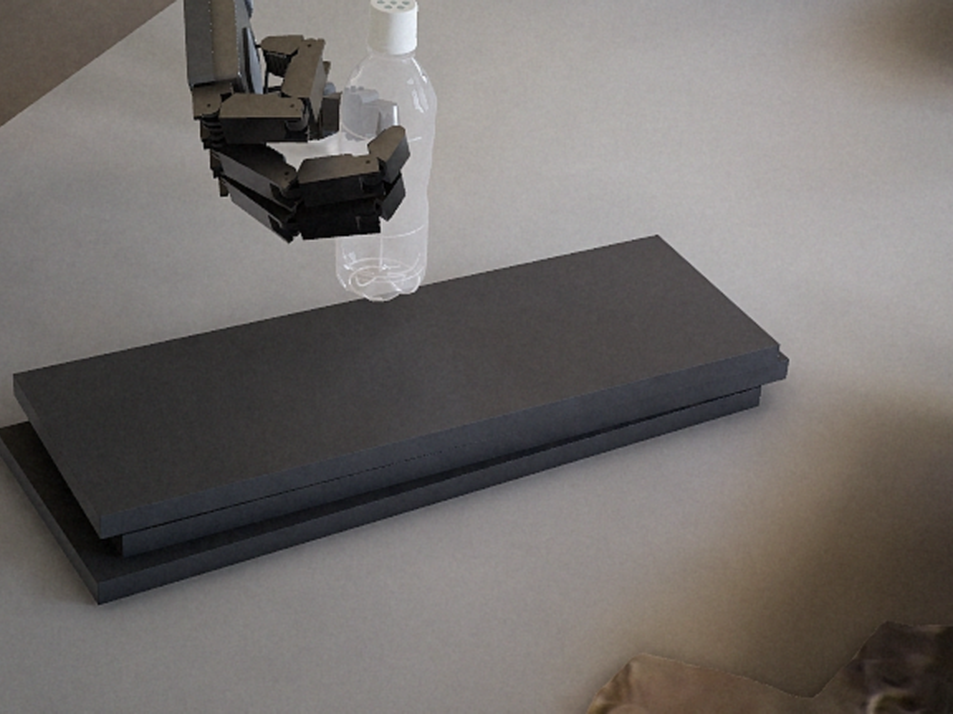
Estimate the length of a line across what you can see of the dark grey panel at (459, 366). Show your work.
True size ≈ 49.6 cm
Endpoints: (51, 457), (735, 305)
Apparent size = √((735 - 51)² + (457 - 305)²) = 701 px
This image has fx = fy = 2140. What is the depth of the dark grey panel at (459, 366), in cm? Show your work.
Depth = focal length · true size / apparent size = 2140 · 49.6 / 701 = 151.4 cm
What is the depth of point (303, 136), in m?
1.36
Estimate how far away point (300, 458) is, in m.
1.34
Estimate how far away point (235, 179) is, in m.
1.38
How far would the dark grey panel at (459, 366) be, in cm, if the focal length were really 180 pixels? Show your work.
Depth = focal length · true size / apparent size = 180 · 49.6 / 701 = 12.7 cm
